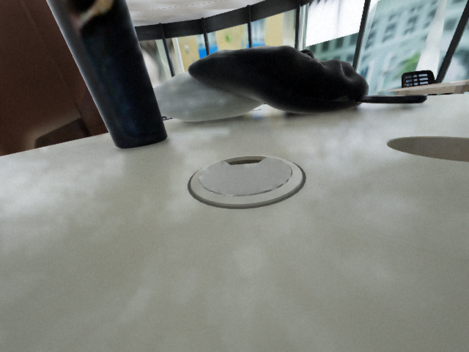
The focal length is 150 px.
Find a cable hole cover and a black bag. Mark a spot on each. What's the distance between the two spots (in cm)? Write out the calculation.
Cable hole cover: at (252, 180), depth ~ 7.1 cm
Black bag: at (306, 80), depth ~ 27.4 cm
Gap across the image ~ 22.1 cm
Depth gap = 27.4 - 7.1 = 20.3 cm
Straight-line distance = sqrt(gap across the image**2 + depth gap**2) = sqrt(22.1**2 + 20.3**2) = 30.0 cm
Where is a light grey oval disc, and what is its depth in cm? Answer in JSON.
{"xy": [211, 105], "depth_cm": 37.2}
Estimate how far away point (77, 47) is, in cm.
15.1
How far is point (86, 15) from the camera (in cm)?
14.1
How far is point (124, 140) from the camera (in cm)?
19.1
